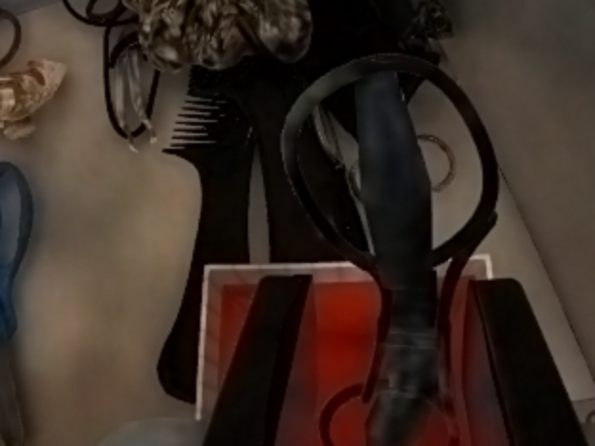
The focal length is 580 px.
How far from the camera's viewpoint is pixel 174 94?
0.922 ft

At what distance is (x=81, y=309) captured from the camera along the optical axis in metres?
0.243

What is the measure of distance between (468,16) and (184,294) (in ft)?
0.550

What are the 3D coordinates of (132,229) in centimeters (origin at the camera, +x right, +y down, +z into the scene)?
(-7.4, 0.5, 25.5)

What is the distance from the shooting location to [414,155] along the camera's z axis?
0.215 feet

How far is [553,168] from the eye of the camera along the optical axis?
193 millimetres

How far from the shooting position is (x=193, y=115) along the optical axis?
0.900ft

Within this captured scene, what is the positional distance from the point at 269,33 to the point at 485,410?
0.666 feet

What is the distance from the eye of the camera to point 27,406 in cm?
22.8

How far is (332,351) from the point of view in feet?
0.726

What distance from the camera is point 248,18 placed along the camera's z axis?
0.770ft

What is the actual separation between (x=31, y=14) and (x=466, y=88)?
26.1cm

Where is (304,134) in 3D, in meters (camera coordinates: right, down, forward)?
(0.003, -0.038, 0.249)

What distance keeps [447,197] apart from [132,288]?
14.1cm

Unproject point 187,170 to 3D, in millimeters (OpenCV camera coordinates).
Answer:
(-50, -23, 263)

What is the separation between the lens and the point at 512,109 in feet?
0.701

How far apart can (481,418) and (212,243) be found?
7.38 inches
